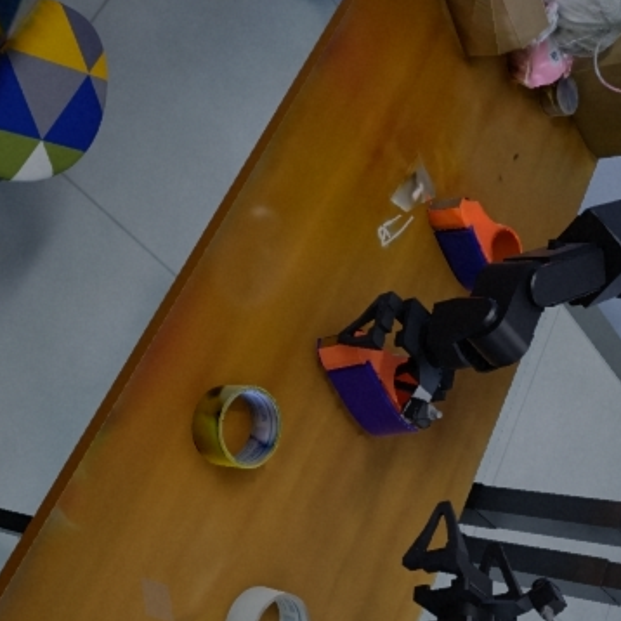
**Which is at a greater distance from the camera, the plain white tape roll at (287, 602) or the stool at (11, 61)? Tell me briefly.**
I think the stool.

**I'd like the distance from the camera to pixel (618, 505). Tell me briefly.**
About 1.45 m from the camera.

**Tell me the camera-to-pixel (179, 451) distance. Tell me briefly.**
1.01 m from the camera.

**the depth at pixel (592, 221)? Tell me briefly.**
That's 1.12 m.

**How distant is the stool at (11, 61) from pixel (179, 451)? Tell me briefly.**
Around 0.57 m.

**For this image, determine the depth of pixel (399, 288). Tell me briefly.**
Looks like 1.26 m.

